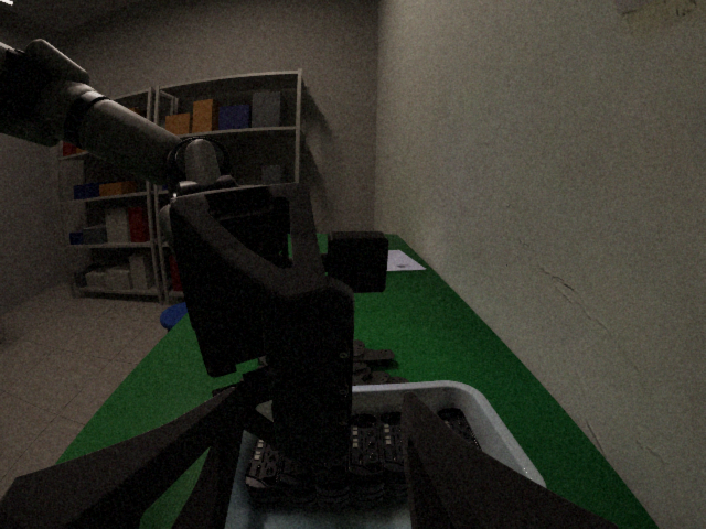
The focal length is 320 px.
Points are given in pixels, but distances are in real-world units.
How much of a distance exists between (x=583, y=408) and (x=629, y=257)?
219 millimetres

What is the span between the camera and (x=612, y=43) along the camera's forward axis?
0.24 m

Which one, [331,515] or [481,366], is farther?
[481,366]

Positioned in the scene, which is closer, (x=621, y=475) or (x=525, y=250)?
(x=621, y=475)

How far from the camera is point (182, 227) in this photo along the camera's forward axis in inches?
4.52

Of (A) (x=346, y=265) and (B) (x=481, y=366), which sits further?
(B) (x=481, y=366)

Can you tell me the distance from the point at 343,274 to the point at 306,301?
13.0 cm

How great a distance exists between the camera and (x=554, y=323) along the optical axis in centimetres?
43.1

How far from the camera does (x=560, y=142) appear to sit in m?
0.40

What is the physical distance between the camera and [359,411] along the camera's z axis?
13.36 inches

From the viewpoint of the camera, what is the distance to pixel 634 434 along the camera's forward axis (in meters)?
0.23

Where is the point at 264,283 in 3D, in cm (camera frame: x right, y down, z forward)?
(-2.6, 0.6, 9.2)

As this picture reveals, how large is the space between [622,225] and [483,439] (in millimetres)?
301

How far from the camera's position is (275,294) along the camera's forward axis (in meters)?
0.09

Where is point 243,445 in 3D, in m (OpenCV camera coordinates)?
(-0.113, 0.187, 0.278)

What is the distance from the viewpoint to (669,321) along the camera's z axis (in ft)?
0.70

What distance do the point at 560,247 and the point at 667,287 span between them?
0.21 meters
